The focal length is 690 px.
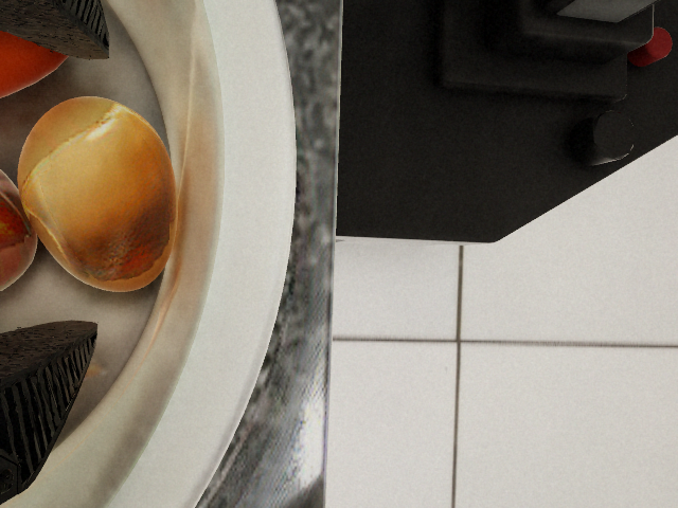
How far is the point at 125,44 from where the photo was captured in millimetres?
216

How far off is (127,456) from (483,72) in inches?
26.00

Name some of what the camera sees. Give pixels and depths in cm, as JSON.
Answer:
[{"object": "golden-brown onion", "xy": [120, 185], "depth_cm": 17.6}]

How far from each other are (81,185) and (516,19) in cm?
57.3

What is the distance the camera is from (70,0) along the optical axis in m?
0.15

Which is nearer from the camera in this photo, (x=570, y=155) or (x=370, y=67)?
(x=370, y=67)

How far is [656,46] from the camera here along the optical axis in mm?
757

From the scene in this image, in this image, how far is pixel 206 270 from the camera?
13.7 centimetres

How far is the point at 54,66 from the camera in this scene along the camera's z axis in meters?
0.20

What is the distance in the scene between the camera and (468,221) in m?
0.75

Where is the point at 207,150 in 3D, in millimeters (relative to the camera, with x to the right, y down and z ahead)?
(-29, -23, 151)

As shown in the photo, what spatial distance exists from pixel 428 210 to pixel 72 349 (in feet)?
1.97

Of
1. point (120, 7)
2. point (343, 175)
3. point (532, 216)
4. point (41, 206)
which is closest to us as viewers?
point (41, 206)

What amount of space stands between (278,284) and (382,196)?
0.60 m

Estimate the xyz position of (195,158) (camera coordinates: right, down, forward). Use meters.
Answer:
(-0.035, -0.023, 0.168)

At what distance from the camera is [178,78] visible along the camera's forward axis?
0.17 meters

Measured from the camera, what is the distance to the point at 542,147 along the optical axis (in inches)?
30.29

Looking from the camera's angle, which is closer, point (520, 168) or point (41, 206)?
point (41, 206)
